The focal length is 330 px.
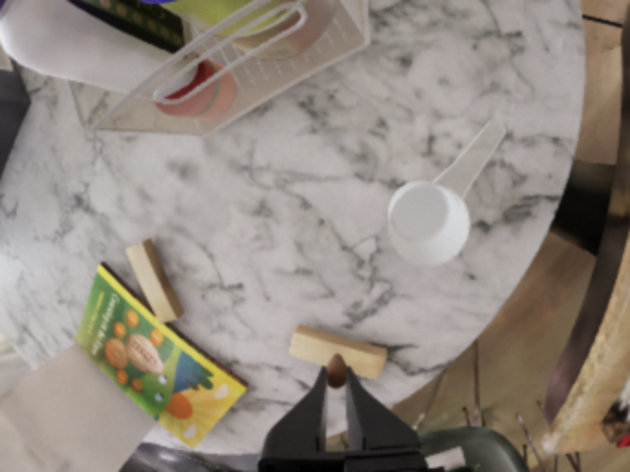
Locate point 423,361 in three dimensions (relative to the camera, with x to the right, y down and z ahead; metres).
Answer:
(0.090, 0.107, 0.258)

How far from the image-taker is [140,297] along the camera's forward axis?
295mm

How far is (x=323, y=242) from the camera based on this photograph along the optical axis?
0.248m

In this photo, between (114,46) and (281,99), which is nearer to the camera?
(114,46)

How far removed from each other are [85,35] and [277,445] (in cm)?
17.9

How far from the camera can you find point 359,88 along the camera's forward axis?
21.5 cm

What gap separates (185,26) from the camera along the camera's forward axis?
0.163 m

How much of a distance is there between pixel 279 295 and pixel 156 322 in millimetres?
132

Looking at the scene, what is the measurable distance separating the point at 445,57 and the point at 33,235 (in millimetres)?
483

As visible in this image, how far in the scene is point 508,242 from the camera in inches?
8.73

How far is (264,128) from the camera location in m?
0.235

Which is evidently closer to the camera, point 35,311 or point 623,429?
point 623,429

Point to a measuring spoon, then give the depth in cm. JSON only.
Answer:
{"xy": [427, 242], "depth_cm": 22.8}

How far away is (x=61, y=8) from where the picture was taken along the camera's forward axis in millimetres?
80

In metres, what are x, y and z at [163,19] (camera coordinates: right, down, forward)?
(-0.084, -0.116, 0.142)

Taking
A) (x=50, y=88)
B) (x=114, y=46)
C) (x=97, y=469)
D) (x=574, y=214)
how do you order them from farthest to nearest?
(x=574, y=214) → (x=50, y=88) → (x=97, y=469) → (x=114, y=46)

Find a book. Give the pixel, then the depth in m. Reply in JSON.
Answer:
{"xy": [112, 321], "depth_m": 0.304}

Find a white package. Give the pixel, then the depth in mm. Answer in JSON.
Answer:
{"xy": [43, 432], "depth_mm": 215}

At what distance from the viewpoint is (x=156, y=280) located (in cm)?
27.0

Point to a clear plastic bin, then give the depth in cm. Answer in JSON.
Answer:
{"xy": [237, 90], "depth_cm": 18.0}

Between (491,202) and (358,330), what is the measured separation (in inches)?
5.64
